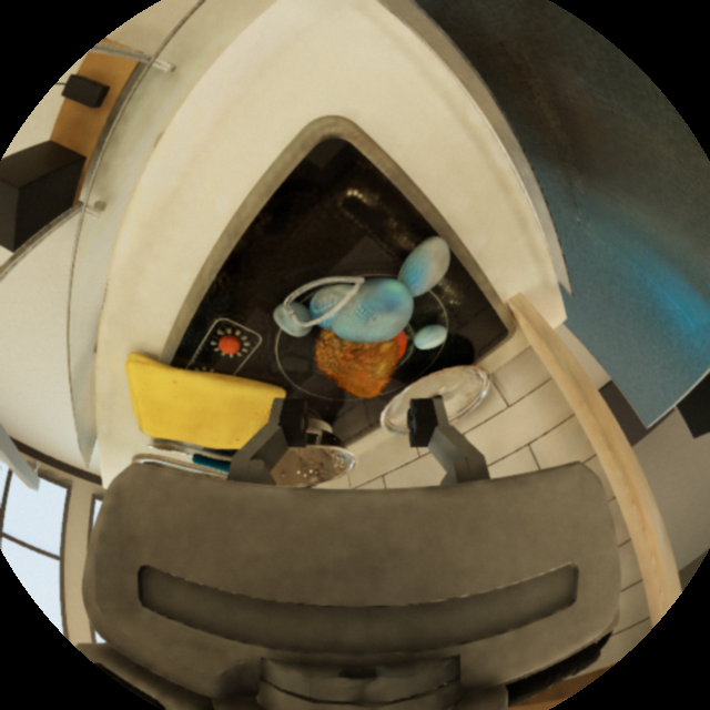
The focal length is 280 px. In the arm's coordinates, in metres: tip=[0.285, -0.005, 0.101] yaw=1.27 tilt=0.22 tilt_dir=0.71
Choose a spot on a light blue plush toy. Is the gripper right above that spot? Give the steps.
Light blue plush toy: pixel (362, 311)
Where the gripper would land: (353, 383)
Gap right in the image ≈ 0.005 m
Gap up in the image ≈ 0.038 m
Image right, in the arm's axes = (cos(yaw), sin(yaw)) = (cos(1.27), sin(1.27)) = (0.296, 0.955)
Image up, in the arm's axes = (-sin(yaw), cos(yaw)) = (-0.955, 0.296)
Move = gap right · image right + gap up · image up = 0.005 · (0.296, 0.955) + 0.038 · (-0.955, 0.296) = (-0.035, 0.016) m
New position = tip + move = (0.285, -0.005) + (-0.035, 0.016) = (0.250, 0.011) m
Length of the move = √((-0.035)² + 0.016²) = 0.038 m
Lined up (within 0.02 m)? 0.038 ≥ 0.02, so no
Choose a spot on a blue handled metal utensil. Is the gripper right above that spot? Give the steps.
Blue handled metal utensil: pixel (205, 462)
Where the gripper would land: (353, 383)
Gap right in the image ≈ -0.146 m
Gap up in the image ≈ -0.134 m
Image right, in the arm's axes = (cos(yaw), sin(yaw)) = (cos(1.27), sin(1.27)) = (0.296, 0.955)
Image up, in the arm's axes = (-sin(yaw), cos(yaw)) = (-0.955, 0.296)
Move = gap right · image right + gap up · image up = -0.146 · (0.296, 0.955) + (-0.134) · (-0.955, 0.296) = (0.085, -0.179) m
New position = tip + move = (0.285, -0.005) + (0.085, -0.179) = (0.370, -0.184) m
Length of the move = √(0.085² + (-0.179)²) = 0.198 m
Lined up (within 0.02 m)? 0.198 ≥ 0.02, so no
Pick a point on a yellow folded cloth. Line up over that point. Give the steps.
Yellow folded cloth: pixel (188, 414)
Where the gripper would land: (353, 383)
Gap right in the image ≈ -0.119 m
Gap up in the image ≈ -0.048 m
Image right, in the arm's axes = (cos(yaw), sin(yaw)) = (cos(1.27), sin(1.27)) = (0.296, 0.955)
Image up, in the arm's axes = (-sin(yaw), cos(yaw)) = (-0.955, 0.296)
Move = gap right · image right + gap up · image up = -0.119 · (0.296, 0.955) + (-0.048) · (-0.955, 0.296) = (0.011, -0.128) m
New position = tip + move = (0.285, -0.005) + (0.011, -0.128) = (0.296, -0.133) m
Length of the move = √(0.011² + (-0.128)²) = 0.128 m
Lined up before moving (within 0.02 m)? 0.128 ≥ 0.02, so no
